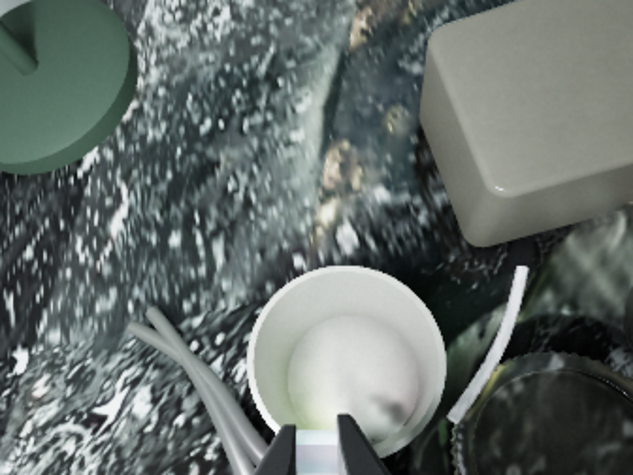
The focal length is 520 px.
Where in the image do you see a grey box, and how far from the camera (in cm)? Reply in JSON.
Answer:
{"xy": [539, 151], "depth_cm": 18.1}

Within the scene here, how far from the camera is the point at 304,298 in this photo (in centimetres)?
18.1

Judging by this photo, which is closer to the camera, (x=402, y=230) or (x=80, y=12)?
(x=402, y=230)

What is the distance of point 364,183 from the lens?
24.1cm

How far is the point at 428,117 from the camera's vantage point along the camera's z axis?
23.1 centimetres

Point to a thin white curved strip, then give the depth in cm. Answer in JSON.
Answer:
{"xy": [517, 287], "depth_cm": 20.8}

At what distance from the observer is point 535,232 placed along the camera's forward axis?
0.22m

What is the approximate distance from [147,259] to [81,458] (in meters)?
0.09

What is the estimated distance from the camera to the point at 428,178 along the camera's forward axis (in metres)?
0.24

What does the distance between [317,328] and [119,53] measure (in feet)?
0.58

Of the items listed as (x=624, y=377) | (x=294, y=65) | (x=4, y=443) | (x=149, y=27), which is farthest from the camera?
(x=149, y=27)

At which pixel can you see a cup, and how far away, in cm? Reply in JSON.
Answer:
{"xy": [400, 366], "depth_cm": 20.6}

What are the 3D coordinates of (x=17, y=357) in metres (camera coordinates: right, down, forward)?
(-0.141, 0.056, 0.228)

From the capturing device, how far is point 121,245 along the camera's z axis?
0.24 m

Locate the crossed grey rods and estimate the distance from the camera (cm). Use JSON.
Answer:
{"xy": [238, 434], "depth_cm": 19.6}

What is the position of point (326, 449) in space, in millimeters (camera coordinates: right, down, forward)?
(2, 44, 105)

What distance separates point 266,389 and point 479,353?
0.09 metres

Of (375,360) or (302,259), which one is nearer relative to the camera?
(375,360)

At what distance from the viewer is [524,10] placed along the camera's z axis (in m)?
0.20

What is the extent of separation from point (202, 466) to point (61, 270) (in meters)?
0.12

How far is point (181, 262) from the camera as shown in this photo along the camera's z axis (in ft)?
0.78
